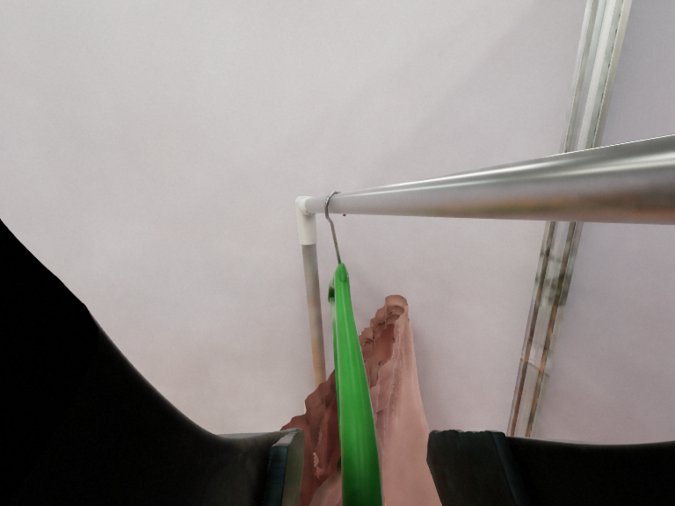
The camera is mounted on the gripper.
The clothes rack near x=624, y=189 lies at roughly 4cm from the camera.
The estimated depth of the green hanger near x=353, y=374 from the camera is 9cm.
The nearer to the camera, of the spot at x=644, y=412 and the spot at x=487, y=26, is the spot at x=644, y=412.
The range from the camera to the spot at x=439, y=328 is 38cm.
From the viewpoint of this photo, the spot at x=47, y=97 is 34cm away.
The Euclidean distance from the spot at x=439, y=328 to the green hanger near x=353, y=374 measures 35cm.
The z-distance from the camera to the spot at x=388, y=104 is 32cm.
The image puts the spot at x=392, y=336 at a depth of 37cm.
